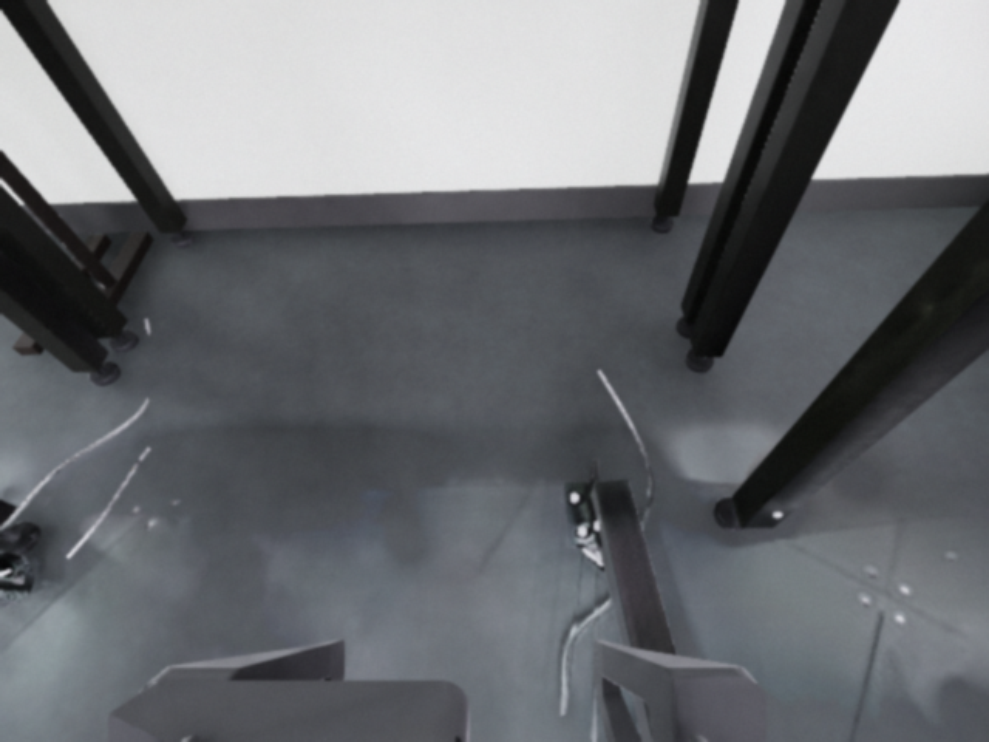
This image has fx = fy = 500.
In gripper-forward terms, how far away is pixel (983, 249) from the tips?
13.6 cm
Compared with the jaws, is pixel (983, 249) on the left or the right?
Right
